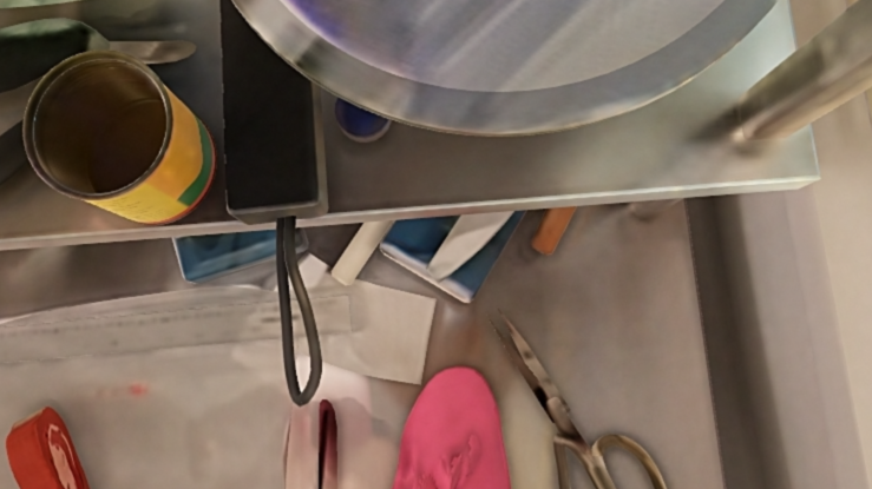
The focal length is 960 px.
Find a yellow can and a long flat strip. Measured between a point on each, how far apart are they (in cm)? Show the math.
Yellow can: at (93, 125), depth ≈ 55.8 cm
Long flat strip: at (118, 338), depth ≈ 85.1 cm
Offset across the image ≈ 18.7 cm
Depth offset = 85.1 − 55.8 = 29.3 cm
Distance = √(offset across the image² + depth offset²) = √(18.7² + 29.3²) = 34.8 cm
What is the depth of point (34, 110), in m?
0.481
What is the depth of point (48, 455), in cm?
78.1
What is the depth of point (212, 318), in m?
0.843
